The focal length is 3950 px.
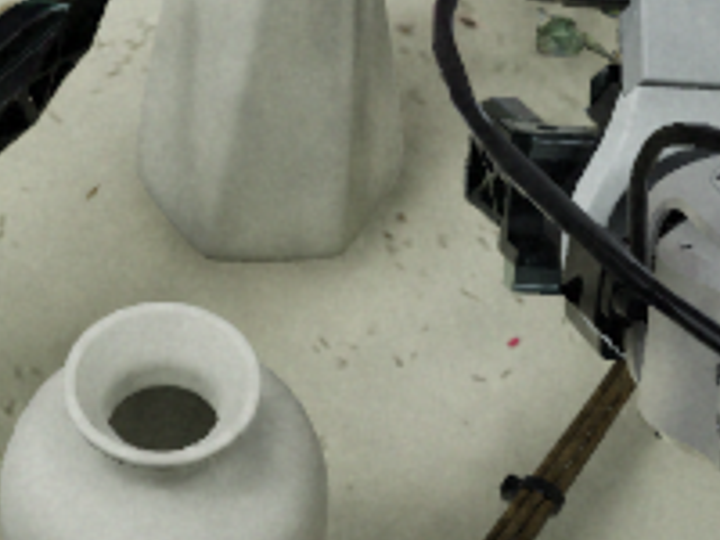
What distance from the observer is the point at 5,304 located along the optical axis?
1.079 meters

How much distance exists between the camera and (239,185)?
3.487ft

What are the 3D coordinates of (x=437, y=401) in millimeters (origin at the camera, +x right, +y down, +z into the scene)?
(21, 35, 1062)

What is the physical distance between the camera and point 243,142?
1050 millimetres

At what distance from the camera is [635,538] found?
1.037 m

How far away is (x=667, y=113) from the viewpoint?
89.3 centimetres

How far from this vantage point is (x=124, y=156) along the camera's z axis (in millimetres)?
1112

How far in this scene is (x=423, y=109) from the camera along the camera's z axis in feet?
3.691

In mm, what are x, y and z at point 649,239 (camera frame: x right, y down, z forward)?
(63, -7, 862)

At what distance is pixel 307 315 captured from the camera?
107.9cm

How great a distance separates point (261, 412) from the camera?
0.917 metres

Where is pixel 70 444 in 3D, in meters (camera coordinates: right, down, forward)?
(-0.066, 0.040, 0.909)
